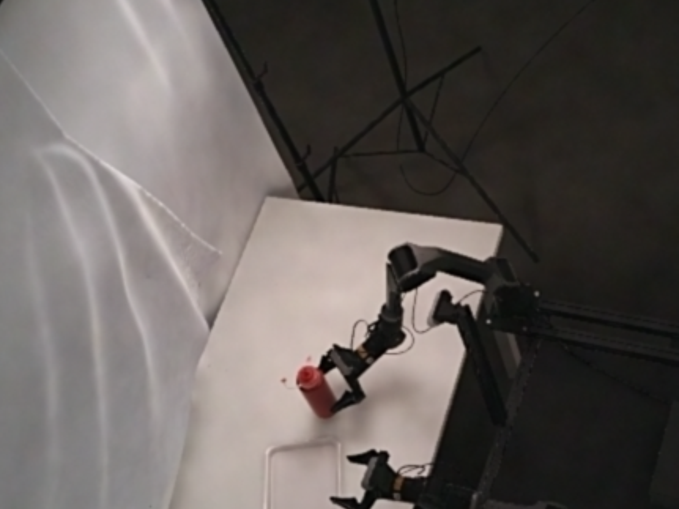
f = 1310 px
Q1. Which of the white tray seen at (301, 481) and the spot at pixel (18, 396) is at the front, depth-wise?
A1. the spot at pixel (18, 396)

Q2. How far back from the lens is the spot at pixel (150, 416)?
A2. ~3.08 m

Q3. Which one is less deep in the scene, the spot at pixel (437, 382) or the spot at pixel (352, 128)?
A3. the spot at pixel (437, 382)

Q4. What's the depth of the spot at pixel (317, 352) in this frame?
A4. ~3.37 m

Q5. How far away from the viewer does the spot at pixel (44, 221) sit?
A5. ~2.68 m

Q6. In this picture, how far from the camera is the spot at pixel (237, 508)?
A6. ~3.19 m

